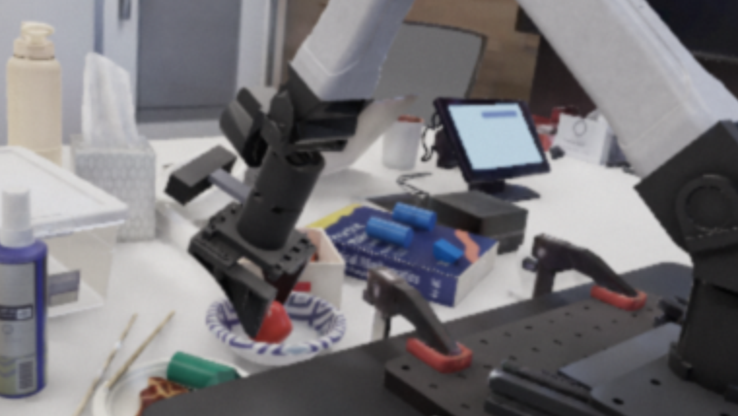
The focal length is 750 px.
Which is nearer to the camera, would you say: the spot at (420, 218) or the spray bottle near (18, 315)? Format: JSON Answer: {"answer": "spray bottle near (18, 315)"}
If I'm looking through this camera, how far away is the black touch screen near (484, 140), in m? Format: JSON Answer: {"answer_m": 1.48}
What's the as-the-crow-flies distance from the black touch screen near (484, 140) to the spray bottle near (18, 315), in m? Format: JSON Answer: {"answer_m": 1.02}
When you look at this picture and think about how far things are from the camera, which would you say is nearer, the spot at (455, 362) or the spot at (336, 12)? Format: JSON Answer: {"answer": "spot at (455, 362)"}
What's the depth of the spot at (373, 20) in this frame, in m? Format: JSON Answer: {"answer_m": 0.61}
